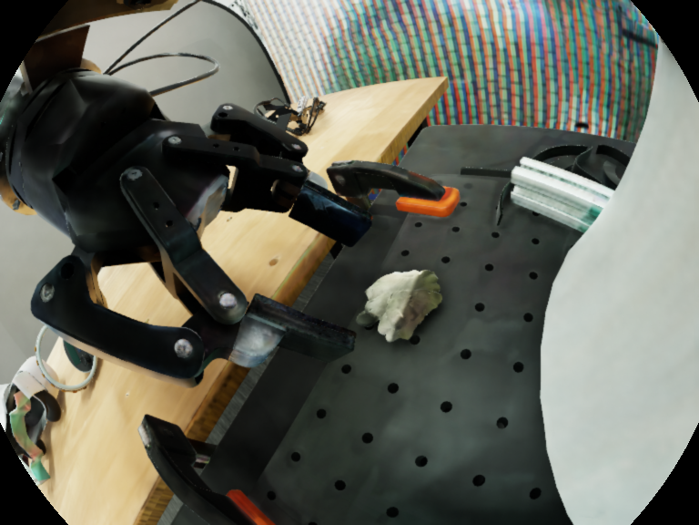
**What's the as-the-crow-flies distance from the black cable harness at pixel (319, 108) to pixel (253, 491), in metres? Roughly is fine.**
0.48

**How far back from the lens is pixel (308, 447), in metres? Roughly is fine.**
0.10

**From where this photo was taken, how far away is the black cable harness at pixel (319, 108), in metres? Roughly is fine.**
0.40

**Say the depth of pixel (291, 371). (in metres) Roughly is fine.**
0.15

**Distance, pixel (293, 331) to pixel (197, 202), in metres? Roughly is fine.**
0.06

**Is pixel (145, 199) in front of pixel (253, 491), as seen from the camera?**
Yep

